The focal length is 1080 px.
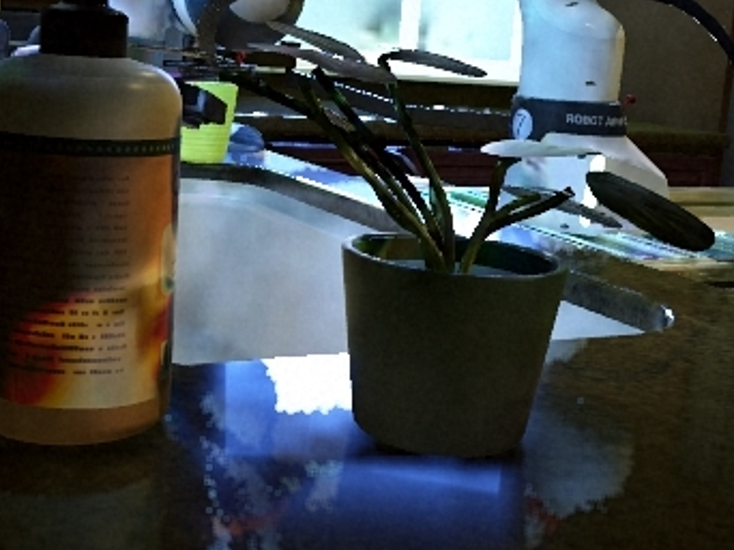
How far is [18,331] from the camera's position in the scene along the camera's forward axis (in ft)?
1.12

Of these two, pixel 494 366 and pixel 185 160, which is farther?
pixel 185 160

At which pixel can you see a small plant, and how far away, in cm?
(453, 349), 36.0 cm

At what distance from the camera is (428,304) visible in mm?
356

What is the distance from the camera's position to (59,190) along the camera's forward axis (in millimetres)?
330

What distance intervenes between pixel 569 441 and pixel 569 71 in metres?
0.81

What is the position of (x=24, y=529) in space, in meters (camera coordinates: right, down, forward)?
(-0.094, 0.070, 0.294)

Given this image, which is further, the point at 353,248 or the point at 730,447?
the point at 730,447

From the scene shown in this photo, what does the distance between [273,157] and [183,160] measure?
143 mm

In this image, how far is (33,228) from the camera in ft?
1.09

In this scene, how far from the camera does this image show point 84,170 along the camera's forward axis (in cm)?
33.0

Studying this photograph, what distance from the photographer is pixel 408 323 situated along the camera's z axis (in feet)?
1.18

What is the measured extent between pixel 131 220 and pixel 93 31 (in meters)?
0.06

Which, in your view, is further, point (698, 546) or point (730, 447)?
point (730, 447)

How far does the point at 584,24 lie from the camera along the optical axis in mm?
1146

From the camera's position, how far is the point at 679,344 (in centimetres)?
55.8

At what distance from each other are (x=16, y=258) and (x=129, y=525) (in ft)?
0.31

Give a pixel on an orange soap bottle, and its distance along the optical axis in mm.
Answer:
(106, 338), 345 mm

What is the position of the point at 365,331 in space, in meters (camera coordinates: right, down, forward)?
(0.000, 0.020, 0.374)
